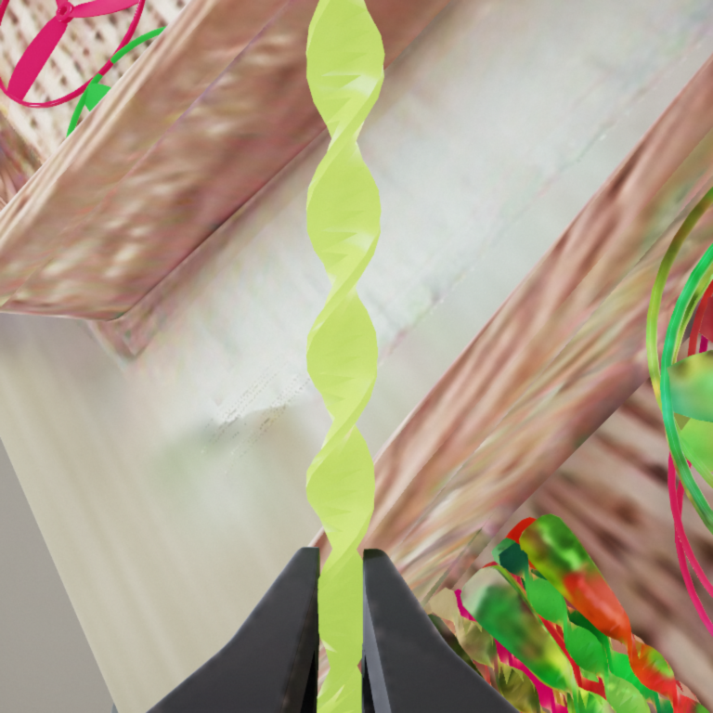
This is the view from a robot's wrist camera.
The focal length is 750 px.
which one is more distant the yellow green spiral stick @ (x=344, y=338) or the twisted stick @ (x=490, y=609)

The twisted stick

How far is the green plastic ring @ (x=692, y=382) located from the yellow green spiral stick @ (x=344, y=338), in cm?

12.8 cm

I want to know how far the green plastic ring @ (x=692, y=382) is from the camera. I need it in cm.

19.3 cm

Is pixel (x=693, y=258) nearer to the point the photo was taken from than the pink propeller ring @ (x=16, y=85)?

Yes

